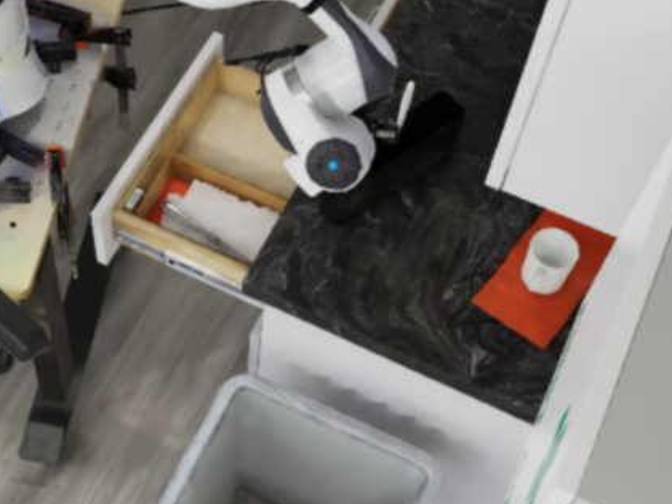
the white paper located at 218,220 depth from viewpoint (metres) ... 2.11
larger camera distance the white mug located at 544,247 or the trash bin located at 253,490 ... trash bin
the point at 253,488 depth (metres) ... 2.33
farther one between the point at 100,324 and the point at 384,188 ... point at 100,324
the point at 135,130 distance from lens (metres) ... 3.06
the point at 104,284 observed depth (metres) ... 2.73
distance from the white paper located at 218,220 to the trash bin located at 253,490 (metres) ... 0.55
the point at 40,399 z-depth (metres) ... 2.58
